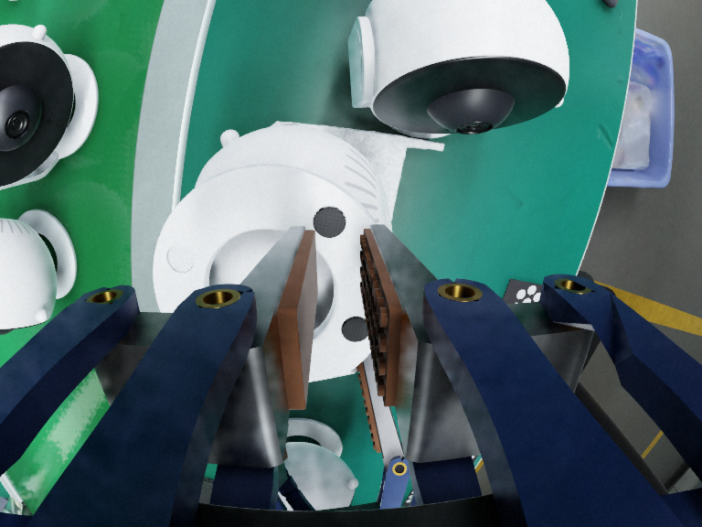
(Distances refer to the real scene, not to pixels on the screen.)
Query: Tell me how far it is between the spot at (x=497, y=450) and the spot at (x=43, y=57). Reply in plain English.
Result: Straight line: 10.6 in.
Query: Depth to the spot at (x=43, y=57), please. Reply in plain English.
Result: It's roughly 5.4 in from the lens.
Query: Now find how far the spot at (x=100, y=326) is from the spot at (x=252, y=39). Reply in plain English.
Result: It comes to 9.4 in.
Query: Check which of the spot at (x=497, y=450) and the spot at (x=487, y=123) is farther from the camera. Reply in plain English.
Result: The more distant is the spot at (x=487, y=123).
Query: What's the distance from my viewpoint to the spot at (x=338, y=128)? Reply in plain English.
Result: Roughly 7.9 in.
Query: For the spot at (x=252, y=39) and the spot at (x=100, y=326), whose distance to the camera is larger? Reply in plain English.
Result: Probably the spot at (x=252, y=39).
Query: the depth at the spot at (x=669, y=96)? Reply in plain English.
Result: Close to 27.5 in.
